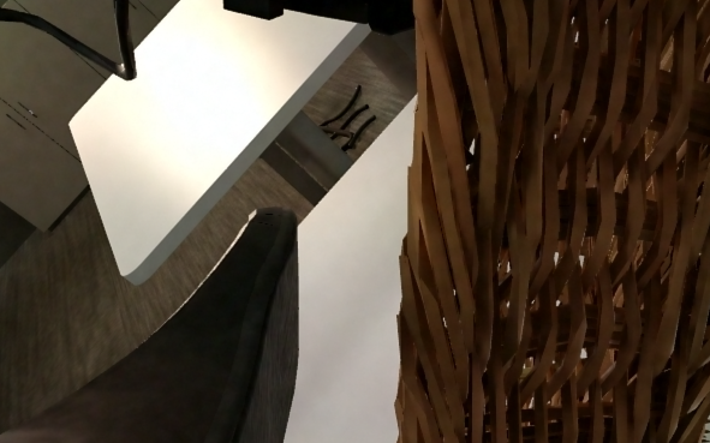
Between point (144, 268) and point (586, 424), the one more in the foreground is point (586, 424).
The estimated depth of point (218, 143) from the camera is 48.6in.
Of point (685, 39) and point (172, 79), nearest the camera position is point (685, 39).
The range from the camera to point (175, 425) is 2.5in.
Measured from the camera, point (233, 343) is 3.2in away.
